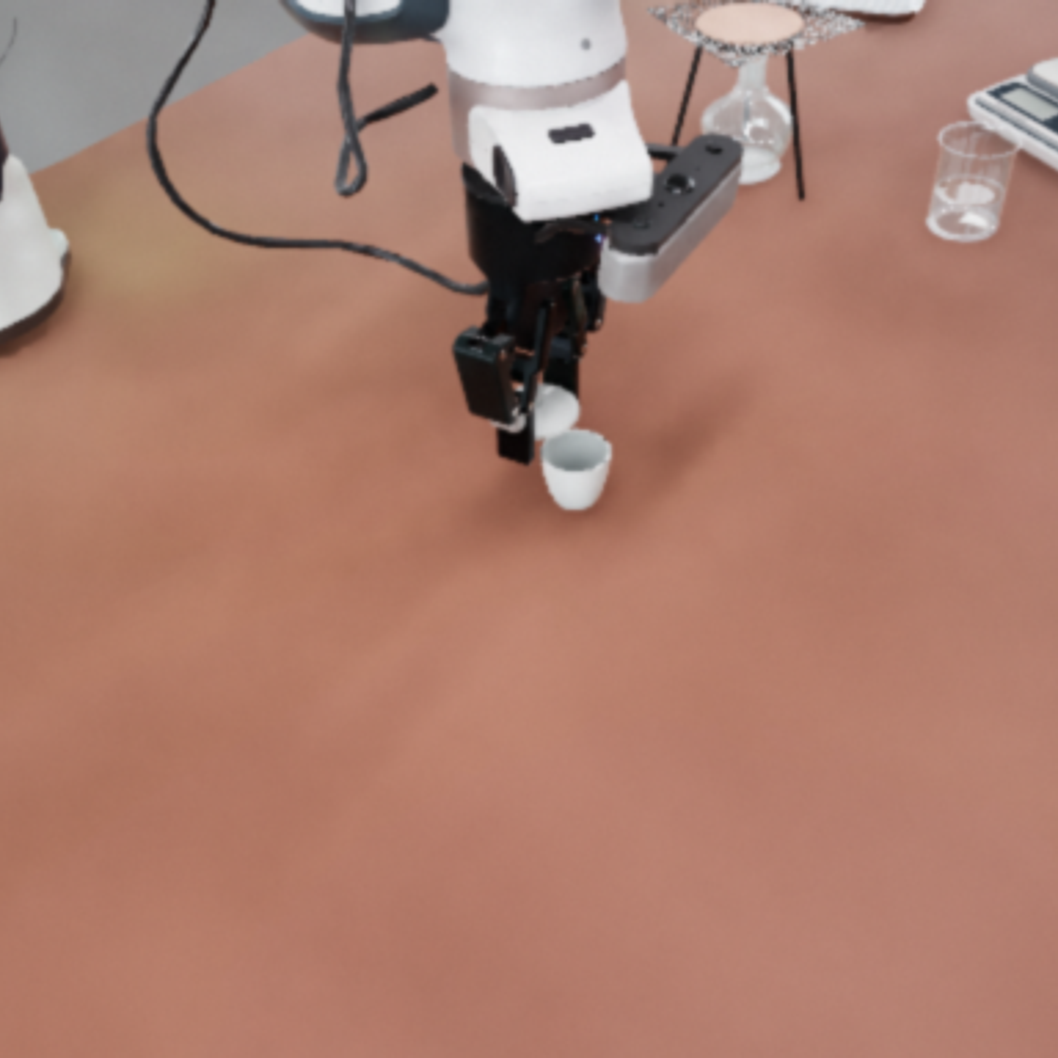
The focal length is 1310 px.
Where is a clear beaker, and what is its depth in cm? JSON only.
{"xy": [971, 191], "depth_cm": 97.0}
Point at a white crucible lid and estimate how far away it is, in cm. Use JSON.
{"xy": [549, 417], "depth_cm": 77.7}
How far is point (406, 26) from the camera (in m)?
0.610
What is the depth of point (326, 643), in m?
0.746
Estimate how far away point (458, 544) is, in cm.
79.8
